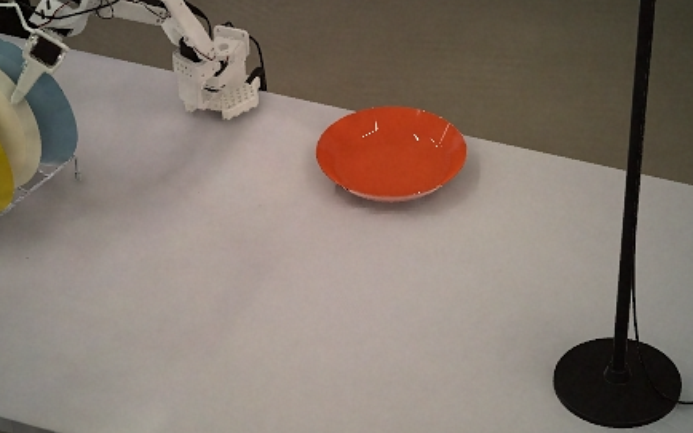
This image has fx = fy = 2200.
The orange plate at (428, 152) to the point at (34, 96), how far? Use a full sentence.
The distance separating the orange plate at (428, 152) and the point at (34, 96) is roughly 0.53 meters.
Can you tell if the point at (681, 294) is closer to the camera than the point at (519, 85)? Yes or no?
Yes.
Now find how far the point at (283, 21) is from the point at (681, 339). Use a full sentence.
Between the point at (681, 339) and the point at (283, 21), the distance is 2.02 meters.
